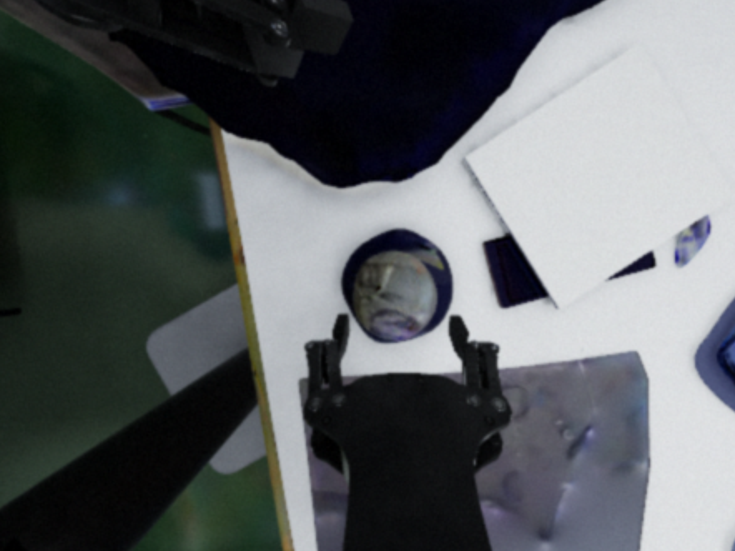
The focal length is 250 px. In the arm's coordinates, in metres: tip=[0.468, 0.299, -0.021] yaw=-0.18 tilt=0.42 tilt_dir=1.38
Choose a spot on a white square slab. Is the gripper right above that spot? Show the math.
White square slab: pixel (622, 152)
Where the gripper would land: (397, 319)
Offset right in the image ≈ 0.222 m
Offset up in the image ≈ 0.156 m
Image right, in the arm's axes = (cos(yaw), sin(yaw)) = (cos(-0.18), sin(-0.18)) = (0.984, -0.179)
Image up, in the arm's axes = (-sin(yaw), cos(yaw)) = (0.179, 0.984)
Move = offset right × image right + offset up × image up = 0.222 × (0.984, -0.179) + 0.156 × (0.179, 0.984) = (0.246, 0.114) m
Goal = tip + move = (0.468, 0.299) + (0.246, 0.114) = (0.714, 0.413) m
Length of the move = √(0.246² + 0.114²) = 0.271 m
Lined up (within 0.02 m)? 0.271 ≥ 0.02, so no
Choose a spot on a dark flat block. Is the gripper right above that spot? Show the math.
Dark flat block: pixel (508, 273)
Where the gripper would land: (397, 319)
Offset right in the image ≈ 0.115 m
Offset up in the image ≈ 0.034 m
Image right, in the arm's axes = (cos(yaw), sin(yaw)) = (cos(-0.18), sin(-0.18)) = (0.984, -0.179)
Image up, in the arm's axes = (-sin(yaw), cos(yaw)) = (0.179, 0.984)
Move = offset right × image right + offset up × image up = 0.115 × (0.984, -0.179) + 0.034 × (0.179, 0.984) = (0.119, 0.013) m
Goal = tip + move = (0.468, 0.299) + (0.119, 0.013) = (0.587, 0.312) m
Length of the move = √(0.119² + 0.013²) = 0.120 m
Lined up (within 0.02 m)? 0.120 ≥ 0.02, so no
